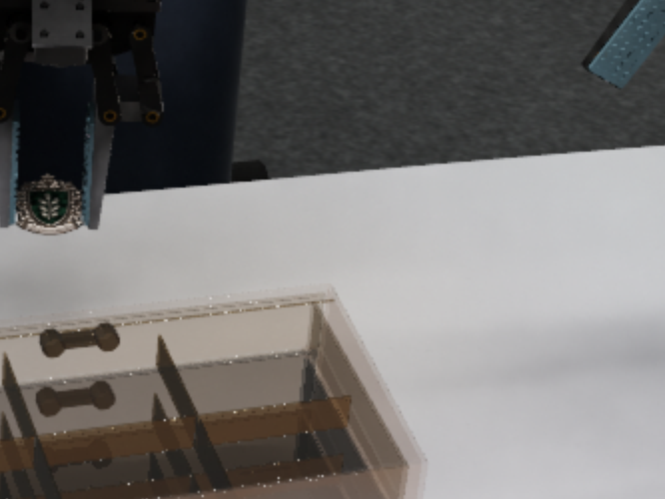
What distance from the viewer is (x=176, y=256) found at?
4.465ft

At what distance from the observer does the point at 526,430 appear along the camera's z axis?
126.0cm

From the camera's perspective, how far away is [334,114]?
2.756 meters

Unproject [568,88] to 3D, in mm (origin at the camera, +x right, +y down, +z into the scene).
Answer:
(266, -181, 2856)

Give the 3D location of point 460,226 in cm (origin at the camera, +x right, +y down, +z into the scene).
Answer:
(7.1, -1.3, 141.3)

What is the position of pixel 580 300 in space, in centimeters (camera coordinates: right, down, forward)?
(13.3, 2.7, 136.3)

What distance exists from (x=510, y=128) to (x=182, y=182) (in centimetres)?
127.0

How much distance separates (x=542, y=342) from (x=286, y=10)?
1.664 metres

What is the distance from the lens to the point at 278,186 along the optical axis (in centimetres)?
142.8

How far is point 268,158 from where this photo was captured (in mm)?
2665

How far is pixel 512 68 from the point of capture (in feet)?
9.460

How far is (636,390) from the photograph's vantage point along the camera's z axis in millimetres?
1298

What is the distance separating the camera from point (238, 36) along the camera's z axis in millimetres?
1522

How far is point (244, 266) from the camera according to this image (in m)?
1.359
